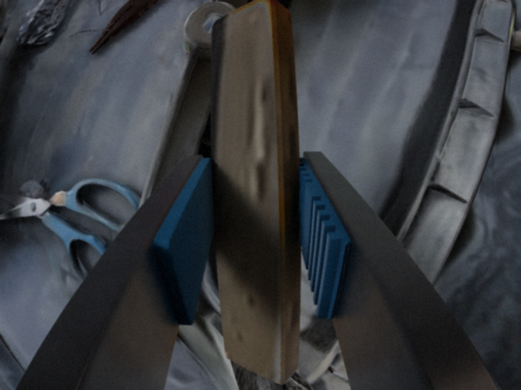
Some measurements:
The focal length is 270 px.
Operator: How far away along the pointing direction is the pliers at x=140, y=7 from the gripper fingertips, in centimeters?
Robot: 17.9 centimeters.
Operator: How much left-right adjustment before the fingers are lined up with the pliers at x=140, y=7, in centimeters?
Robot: Left: 11.1 centimeters.
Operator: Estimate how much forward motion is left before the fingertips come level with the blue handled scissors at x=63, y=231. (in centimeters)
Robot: 7.8 centimeters.
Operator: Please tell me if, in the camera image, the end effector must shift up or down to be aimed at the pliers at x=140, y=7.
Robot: Up.
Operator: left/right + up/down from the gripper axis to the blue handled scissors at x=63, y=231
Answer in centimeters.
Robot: Left: 16.4 centimeters and down: 7.2 centimeters.
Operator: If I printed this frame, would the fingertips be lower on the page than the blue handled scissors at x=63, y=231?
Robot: No.
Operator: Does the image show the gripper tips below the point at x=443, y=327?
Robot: No.
